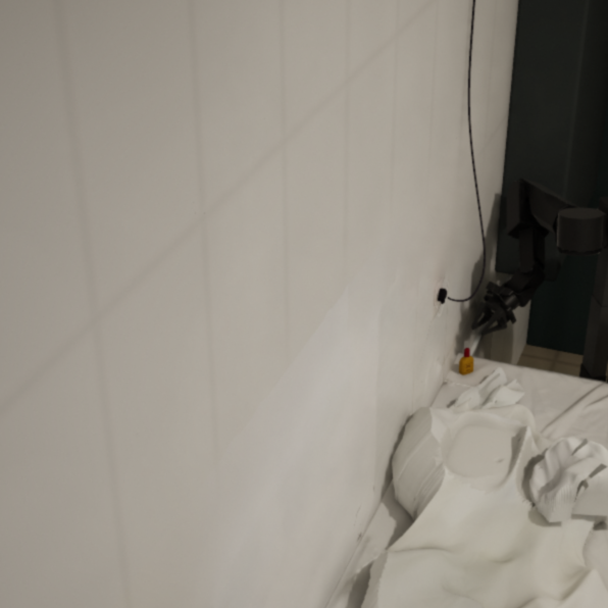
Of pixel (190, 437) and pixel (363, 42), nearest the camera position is pixel (190, 437).
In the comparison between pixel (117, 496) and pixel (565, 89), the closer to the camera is pixel (117, 496).
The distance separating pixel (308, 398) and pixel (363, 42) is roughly 66 cm.
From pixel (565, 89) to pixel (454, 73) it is 73 cm.
